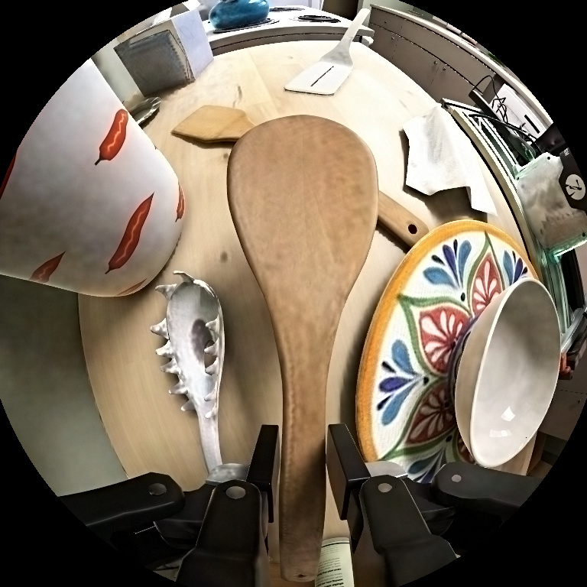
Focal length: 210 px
Operator: Farther one, the white bowl at (507, 407) or the wooden spatula at (214, 123)? Answer in a sentence.
Robot: Ranking the white bowl at (507, 407) and the wooden spatula at (214, 123) by depth, the farther comes out as the wooden spatula.
Operator: Let me know the depth of the white napkin at (438, 140). Answer in a sentence.
Robot: The picture puts the white napkin at (438, 140) at a depth of 150mm.
Operator: Can you tell how far the round grey dish at (140, 115) is from the camera? Answer in a sentence.
Robot: The depth at the round grey dish at (140, 115) is 193mm.
Operator: Let me know whether the wooden spoon at (306, 232) is farther from the camera than 40mm.
Robot: yes
Operator: Has the spot at pixel (95, 209) got more than 40mm of space between it and the camera?
Robot: yes
